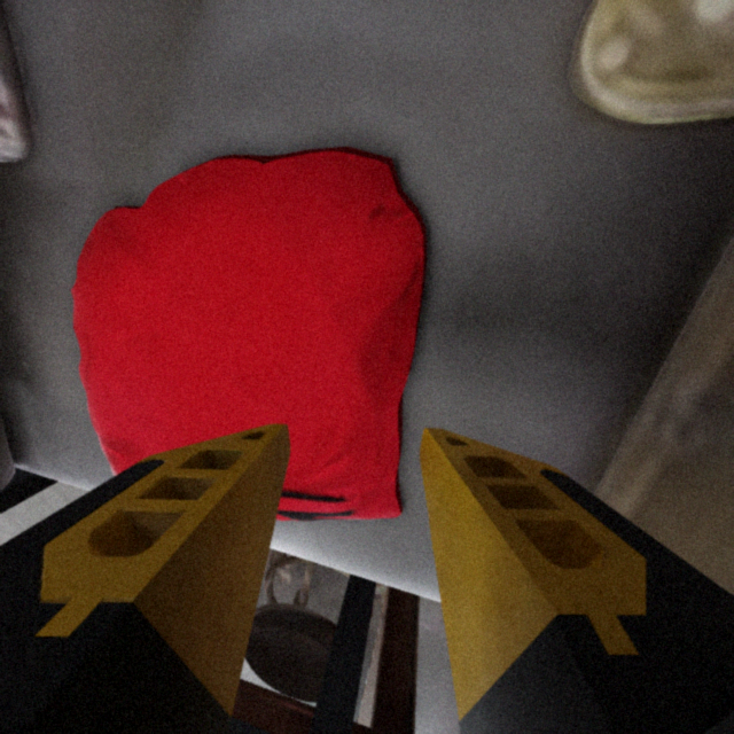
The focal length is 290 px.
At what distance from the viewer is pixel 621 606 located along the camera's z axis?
0.035m

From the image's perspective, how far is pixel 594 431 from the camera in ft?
0.542

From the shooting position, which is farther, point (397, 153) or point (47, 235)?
point (47, 235)

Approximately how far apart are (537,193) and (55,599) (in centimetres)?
19.3

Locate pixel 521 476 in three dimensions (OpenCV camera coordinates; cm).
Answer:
(3.5, 2.5, 6.6)

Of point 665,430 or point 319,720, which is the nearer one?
point 665,430

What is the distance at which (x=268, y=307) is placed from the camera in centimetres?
15.5

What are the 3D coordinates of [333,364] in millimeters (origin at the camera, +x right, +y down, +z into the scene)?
(-19, -2, 158)

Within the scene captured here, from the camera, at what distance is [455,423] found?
18.1 centimetres

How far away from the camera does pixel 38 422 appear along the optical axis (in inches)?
10.21

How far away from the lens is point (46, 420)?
0.841 feet

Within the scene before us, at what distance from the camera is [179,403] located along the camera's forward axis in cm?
18.7

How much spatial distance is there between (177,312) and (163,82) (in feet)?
0.404

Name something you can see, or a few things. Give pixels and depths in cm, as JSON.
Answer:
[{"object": "red cloth", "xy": [276, 267], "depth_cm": 14.8}]

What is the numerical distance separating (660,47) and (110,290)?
0.934 ft

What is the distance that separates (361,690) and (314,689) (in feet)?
1.850

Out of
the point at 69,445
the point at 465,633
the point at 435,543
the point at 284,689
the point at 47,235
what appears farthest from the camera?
the point at 284,689

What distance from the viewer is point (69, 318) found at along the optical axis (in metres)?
0.217
